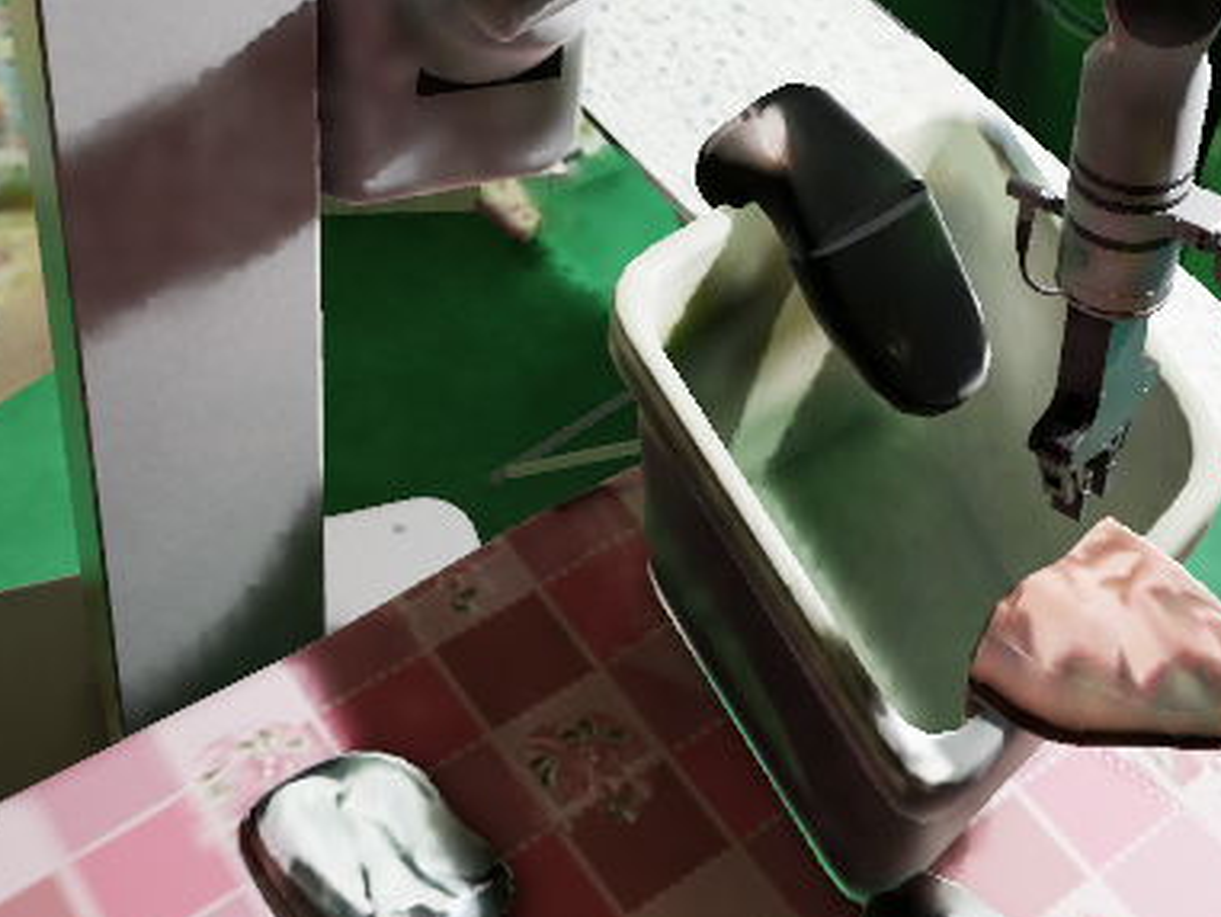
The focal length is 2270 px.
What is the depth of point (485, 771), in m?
1.415
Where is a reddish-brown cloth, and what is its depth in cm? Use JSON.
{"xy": [1126, 684], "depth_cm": 117.5}
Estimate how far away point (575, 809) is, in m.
1.405
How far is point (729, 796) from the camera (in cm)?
142.6
